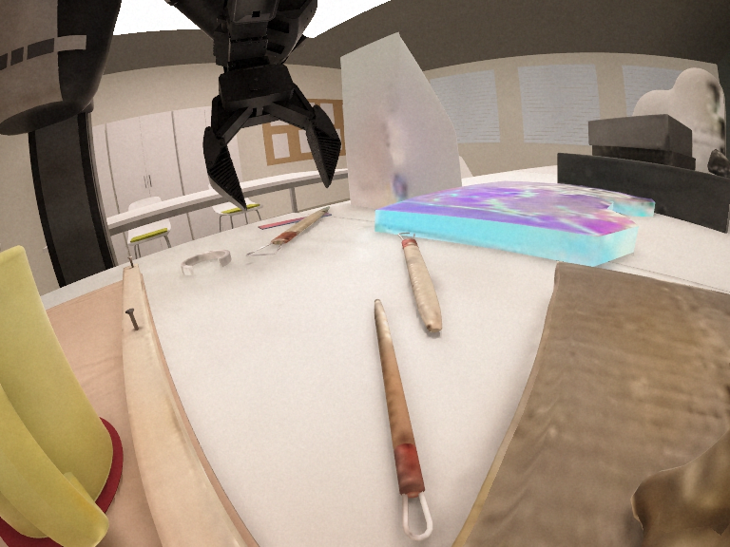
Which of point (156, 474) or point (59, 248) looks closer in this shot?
point (156, 474)

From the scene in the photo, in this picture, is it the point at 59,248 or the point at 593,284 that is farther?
the point at 59,248

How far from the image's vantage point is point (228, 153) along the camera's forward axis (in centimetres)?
27.3

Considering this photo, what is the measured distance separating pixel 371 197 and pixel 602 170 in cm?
53.6

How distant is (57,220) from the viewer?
0.42m

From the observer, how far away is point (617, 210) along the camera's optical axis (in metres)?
0.46

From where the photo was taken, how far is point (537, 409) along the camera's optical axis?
0.270ft

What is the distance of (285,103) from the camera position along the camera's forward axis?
30.4cm

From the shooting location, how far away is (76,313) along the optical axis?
0.24 metres

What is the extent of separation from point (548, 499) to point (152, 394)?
6.12 inches

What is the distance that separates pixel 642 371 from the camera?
0.08 metres

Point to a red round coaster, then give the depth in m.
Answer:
(116, 475), 0.082 m

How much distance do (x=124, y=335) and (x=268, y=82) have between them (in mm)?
281

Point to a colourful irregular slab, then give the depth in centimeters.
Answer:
(583, 212), 33.2 centimeters

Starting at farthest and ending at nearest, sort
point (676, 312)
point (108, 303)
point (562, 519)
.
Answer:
point (108, 303) > point (676, 312) > point (562, 519)

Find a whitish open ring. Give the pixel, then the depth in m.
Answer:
(213, 254), 0.380 m

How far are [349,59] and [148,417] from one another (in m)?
0.67

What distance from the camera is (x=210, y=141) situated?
26.9cm

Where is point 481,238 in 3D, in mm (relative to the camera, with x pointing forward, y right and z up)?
(322, 125, 37)

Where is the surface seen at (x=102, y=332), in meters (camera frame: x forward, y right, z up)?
(0.202, -0.225, -0.051)
